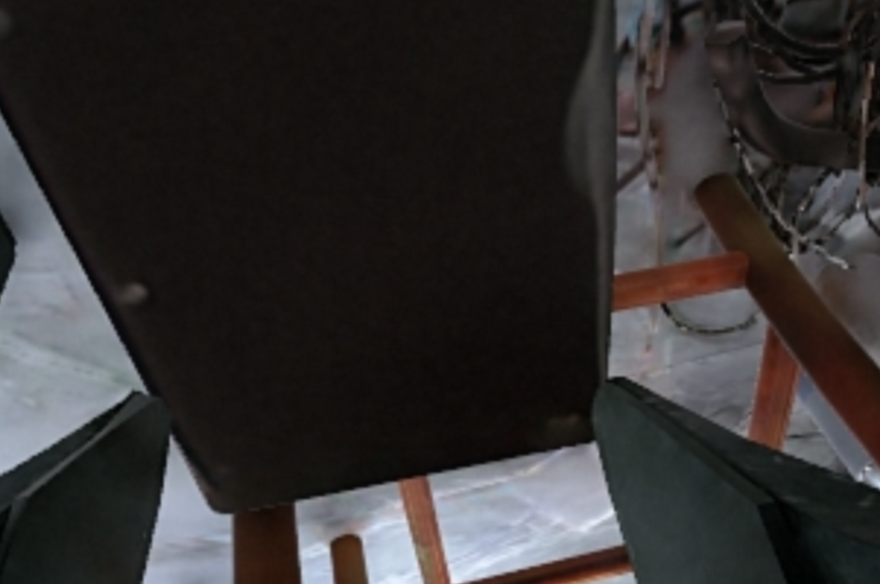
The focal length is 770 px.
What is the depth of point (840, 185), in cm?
64.9
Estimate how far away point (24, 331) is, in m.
0.637
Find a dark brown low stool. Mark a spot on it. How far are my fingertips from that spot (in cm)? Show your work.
Where the fingertips would meet: at (375, 382), depth: about 13.9 cm
Dark brown low stool: at (314, 91), depth: about 26.6 cm
Ahead = object depth - fingertip depth = 26.6 - 13.9 = 12.7 cm
Right of the fingertips: about -2.1 cm
Down from the fingertips: about -7.0 cm
Total distance = sqrt(ahead^2 + right^2 + down^2) = sqrt(12.7^2 + (-2.1)^2 + (-7.0)^2) = 14.7 cm
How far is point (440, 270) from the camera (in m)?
0.319
